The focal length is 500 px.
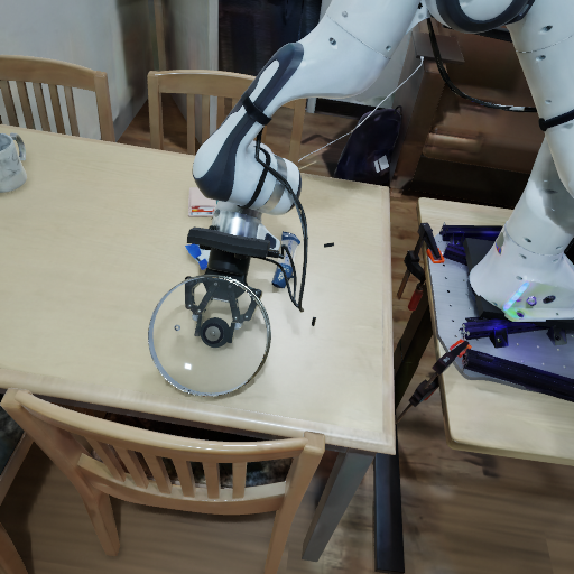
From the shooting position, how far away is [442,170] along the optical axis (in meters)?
2.46

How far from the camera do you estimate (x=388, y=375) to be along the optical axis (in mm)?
917

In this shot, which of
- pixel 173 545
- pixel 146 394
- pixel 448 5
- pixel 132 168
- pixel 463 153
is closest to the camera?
pixel 448 5

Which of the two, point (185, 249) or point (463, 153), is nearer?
point (185, 249)

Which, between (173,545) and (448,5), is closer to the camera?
(448,5)

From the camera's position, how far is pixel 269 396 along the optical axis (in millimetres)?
860

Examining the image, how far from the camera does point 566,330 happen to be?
39.57 inches

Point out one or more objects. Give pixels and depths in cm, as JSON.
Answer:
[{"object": "glass lid", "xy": [202, 320], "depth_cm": 87.0}, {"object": "chair", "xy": [53, 72], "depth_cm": 141.4}]

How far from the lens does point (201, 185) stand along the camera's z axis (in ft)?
2.49

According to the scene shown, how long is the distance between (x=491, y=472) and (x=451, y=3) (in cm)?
148.5

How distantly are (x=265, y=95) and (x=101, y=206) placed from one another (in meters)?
0.62

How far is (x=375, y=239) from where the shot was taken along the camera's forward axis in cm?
117.8

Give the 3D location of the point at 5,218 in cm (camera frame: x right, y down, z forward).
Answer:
(-62.4, -15.3, 109.7)

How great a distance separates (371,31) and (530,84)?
26.0cm

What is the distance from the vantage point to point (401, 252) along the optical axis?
2332 millimetres

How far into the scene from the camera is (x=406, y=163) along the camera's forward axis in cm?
244.1

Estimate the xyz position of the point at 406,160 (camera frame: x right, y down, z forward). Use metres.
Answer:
(0.586, -0.619, 2.432)

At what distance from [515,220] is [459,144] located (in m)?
1.58
